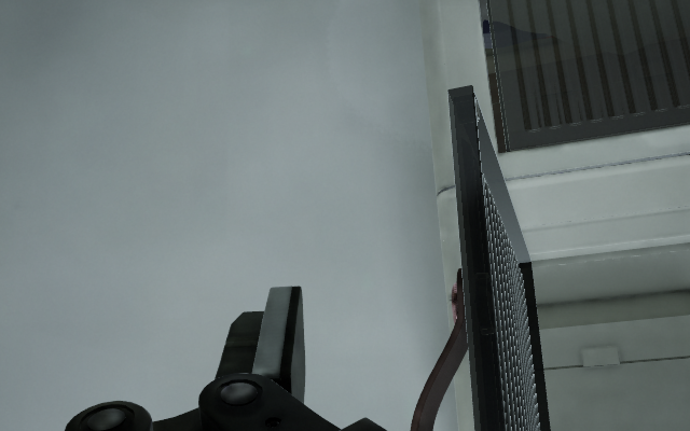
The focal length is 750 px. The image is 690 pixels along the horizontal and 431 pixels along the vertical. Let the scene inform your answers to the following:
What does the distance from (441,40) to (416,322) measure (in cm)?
33.1

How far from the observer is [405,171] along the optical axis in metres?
0.764

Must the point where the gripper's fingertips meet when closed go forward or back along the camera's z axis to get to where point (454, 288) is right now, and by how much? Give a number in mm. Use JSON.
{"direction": "forward", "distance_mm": 41}

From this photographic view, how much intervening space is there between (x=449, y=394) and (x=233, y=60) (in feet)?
1.473

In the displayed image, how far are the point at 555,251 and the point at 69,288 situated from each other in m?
0.601

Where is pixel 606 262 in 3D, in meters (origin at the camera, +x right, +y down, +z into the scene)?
(0.192, 0.034, 0.550)

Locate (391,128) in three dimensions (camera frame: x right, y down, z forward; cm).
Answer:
(4.9, -9.1, 78.4)

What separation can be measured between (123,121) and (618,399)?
61.1 cm

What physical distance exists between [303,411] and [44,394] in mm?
765

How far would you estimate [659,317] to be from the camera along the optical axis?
63.7 cm

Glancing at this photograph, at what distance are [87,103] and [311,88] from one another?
0.283 meters

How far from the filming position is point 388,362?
2.311ft

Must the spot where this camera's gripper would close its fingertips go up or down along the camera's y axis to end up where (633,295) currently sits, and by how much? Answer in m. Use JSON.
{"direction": "down", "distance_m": 0.051}

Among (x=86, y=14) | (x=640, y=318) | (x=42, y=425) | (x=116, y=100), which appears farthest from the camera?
(x=86, y=14)

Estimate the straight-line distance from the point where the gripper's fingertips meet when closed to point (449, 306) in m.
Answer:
0.236

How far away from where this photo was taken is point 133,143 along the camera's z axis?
0.865 m

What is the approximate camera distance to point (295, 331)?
0.444 ft

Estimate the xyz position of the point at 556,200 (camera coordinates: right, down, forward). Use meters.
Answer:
(0.113, -0.008, 0.400)

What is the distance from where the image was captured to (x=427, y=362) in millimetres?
695

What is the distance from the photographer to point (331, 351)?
0.722 m

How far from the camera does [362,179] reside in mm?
773

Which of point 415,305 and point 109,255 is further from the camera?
point 109,255

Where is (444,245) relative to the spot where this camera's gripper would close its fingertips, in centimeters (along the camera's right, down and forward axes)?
(2.2, -0.3, 24.3)

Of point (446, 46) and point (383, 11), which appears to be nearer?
point (446, 46)

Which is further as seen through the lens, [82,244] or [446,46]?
[82,244]

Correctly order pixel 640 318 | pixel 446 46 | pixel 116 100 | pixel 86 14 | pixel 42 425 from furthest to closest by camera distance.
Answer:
pixel 86 14 > pixel 116 100 > pixel 42 425 > pixel 640 318 > pixel 446 46

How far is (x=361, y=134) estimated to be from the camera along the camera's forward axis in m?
0.791
